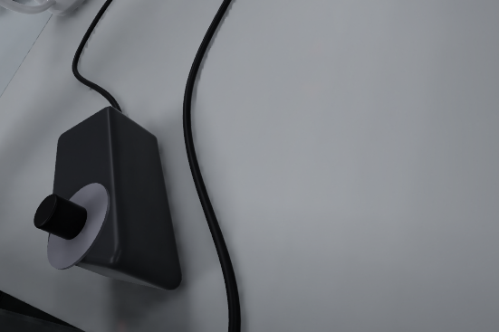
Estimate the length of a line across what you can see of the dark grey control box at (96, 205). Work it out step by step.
True size ≈ 5.0 cm
Opposite edges: (34, 217), (167, 193)
Size in the image = √((167 - 34)² + (217 - 193)²) = 135 px
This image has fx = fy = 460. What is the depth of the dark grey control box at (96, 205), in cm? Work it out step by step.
Depth = focal length · true size / size in the image = 460 · 5.0 / 135 = 17.0 cm
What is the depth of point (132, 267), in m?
0.144
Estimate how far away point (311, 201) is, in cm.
14.4
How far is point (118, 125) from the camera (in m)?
0.191
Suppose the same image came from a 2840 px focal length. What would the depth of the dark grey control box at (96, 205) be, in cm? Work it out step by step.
Depth = focal length · true size / size in the image = 2840 · 5.0 / 135 = 105.2 cm
